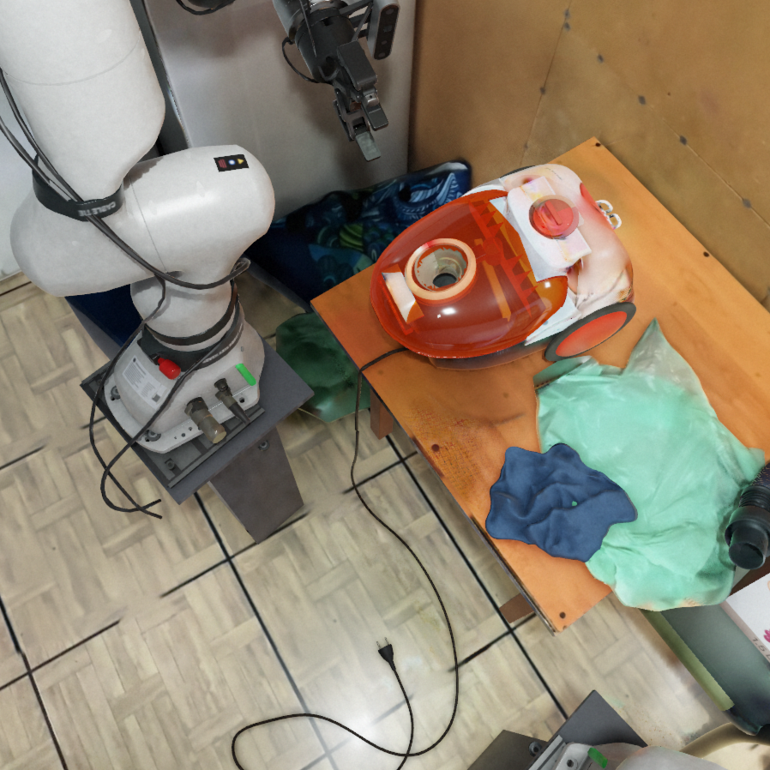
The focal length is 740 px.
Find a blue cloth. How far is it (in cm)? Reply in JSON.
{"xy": [538, 490], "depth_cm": 99.2}
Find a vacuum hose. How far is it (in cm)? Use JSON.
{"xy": [757, 526], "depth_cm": 86.9}
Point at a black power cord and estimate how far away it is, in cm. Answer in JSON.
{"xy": [384, 652], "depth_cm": 154.8}
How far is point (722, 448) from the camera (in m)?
1.027
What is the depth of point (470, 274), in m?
0.934
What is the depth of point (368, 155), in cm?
98.7
